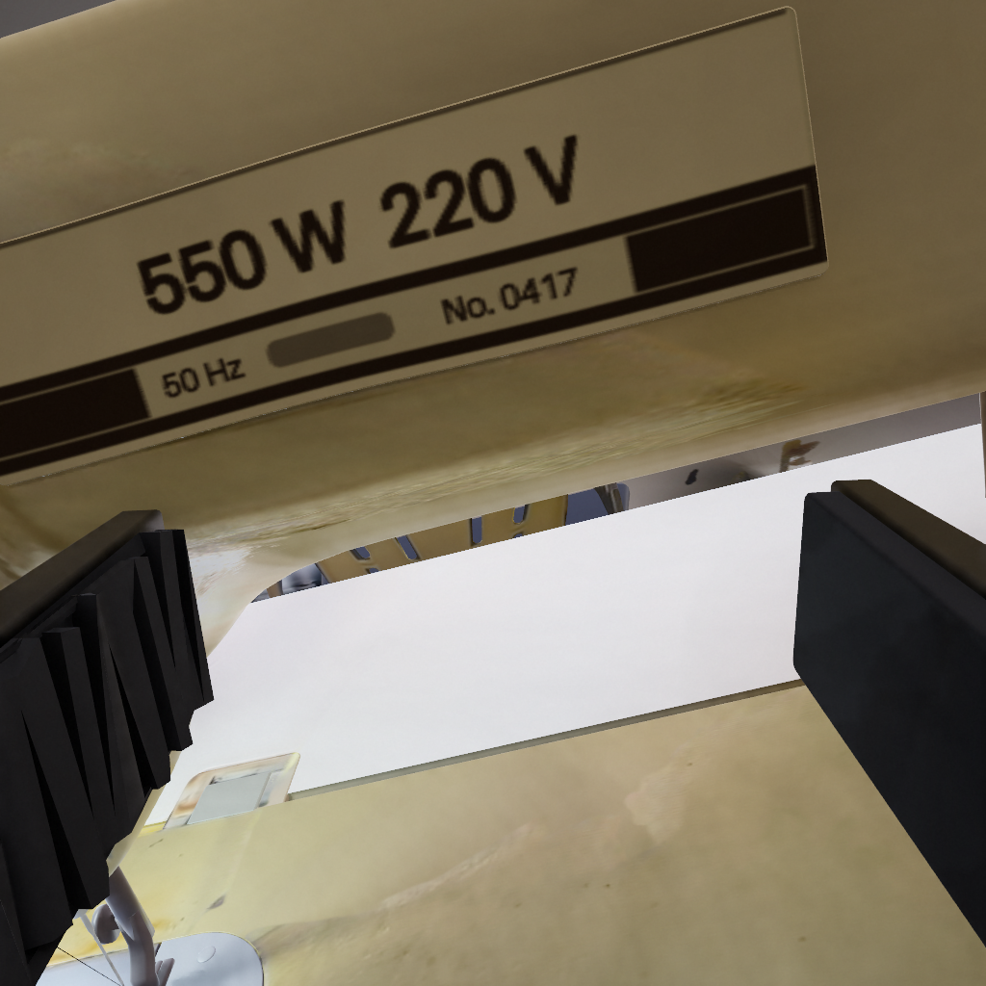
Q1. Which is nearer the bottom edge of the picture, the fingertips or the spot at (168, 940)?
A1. the spot at (168, 940)

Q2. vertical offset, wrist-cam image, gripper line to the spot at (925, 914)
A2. down 13.2 centimetres

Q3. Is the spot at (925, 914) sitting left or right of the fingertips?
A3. right

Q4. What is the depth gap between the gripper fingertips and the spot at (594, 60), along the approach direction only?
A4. 5.6 centimetres

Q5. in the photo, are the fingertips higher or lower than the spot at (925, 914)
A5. higher

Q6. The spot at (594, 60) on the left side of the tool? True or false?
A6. false

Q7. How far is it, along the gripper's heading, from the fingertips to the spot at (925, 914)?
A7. 9.2 centimetres

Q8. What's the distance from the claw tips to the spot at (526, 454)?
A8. 5.9 centimetres

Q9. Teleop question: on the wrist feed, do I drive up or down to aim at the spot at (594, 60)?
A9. up

